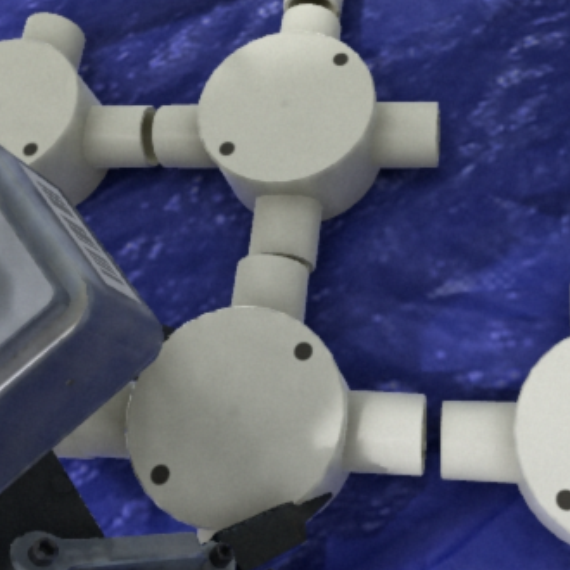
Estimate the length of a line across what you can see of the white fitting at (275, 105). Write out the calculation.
Physical size ≈ 7.3 cm
Edge pixels: (231, 53), (356, 201)
Apparent size = sqrt((356 - 231)^2 + (201 - 53)^2) = 194 px
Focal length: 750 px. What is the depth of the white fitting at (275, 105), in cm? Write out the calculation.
Depth = focal length * physical size / apparent size = 750 * 7.3 / 194 = 28.2 cm
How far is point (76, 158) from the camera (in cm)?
29.4
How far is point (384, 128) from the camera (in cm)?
27.6
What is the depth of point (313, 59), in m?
0.279
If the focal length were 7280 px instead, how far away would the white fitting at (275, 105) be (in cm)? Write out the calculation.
Depth = focal length * physical size / apparent size = 7280 * 7.3 / 194 = 273.9 cm
